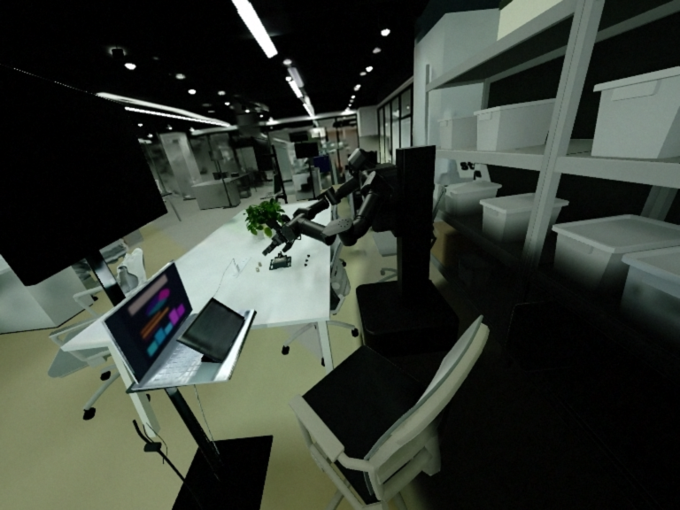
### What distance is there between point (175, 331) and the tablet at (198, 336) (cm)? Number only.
19.6

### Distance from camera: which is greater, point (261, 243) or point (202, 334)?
point (261, 243)

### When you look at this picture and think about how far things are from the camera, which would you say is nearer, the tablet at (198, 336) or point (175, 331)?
tablet at (198, 336)

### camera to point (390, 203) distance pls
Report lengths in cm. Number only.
131.0

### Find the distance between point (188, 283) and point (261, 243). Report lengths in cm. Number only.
62.3

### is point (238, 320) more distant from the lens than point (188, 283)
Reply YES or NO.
NO

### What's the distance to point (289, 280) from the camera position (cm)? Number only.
135.6

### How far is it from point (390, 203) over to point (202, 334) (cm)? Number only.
104.1

